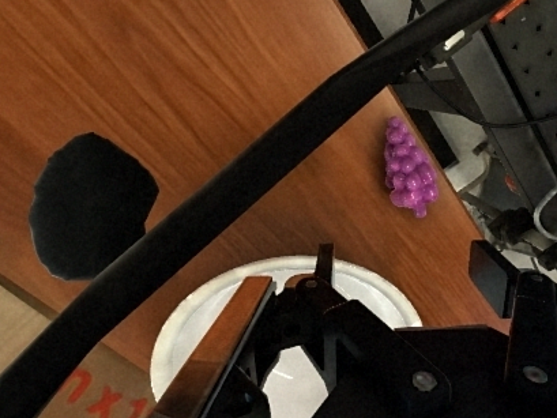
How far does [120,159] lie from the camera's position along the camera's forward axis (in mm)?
51

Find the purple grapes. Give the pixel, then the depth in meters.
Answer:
[410,170], 0.222 meters

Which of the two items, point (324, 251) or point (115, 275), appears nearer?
point (115, 275)

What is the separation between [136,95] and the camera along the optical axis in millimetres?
262

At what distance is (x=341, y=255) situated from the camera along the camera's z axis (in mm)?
292

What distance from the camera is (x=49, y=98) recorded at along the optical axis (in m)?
0.270

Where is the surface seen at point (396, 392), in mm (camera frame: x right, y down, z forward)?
(27, 40, 66)

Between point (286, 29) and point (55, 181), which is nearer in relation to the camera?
point (55, 181)

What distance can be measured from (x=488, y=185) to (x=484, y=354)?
42.69 inches

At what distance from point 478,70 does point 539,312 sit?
271 millimetres

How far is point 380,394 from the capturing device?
0.071 meters

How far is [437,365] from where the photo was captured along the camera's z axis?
0.246ft

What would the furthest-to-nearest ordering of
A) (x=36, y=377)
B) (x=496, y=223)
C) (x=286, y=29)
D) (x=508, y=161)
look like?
(x=496, y=223) > (x=508, y=161) > (x=286, y=29) > (x=36, y=377)

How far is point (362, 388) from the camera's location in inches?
2.92

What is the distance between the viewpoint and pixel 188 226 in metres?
0.039

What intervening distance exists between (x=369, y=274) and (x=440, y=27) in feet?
0.637

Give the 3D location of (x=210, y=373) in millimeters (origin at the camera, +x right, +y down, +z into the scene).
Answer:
(-13, 37, 80)

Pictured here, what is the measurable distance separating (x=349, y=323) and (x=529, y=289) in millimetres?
68
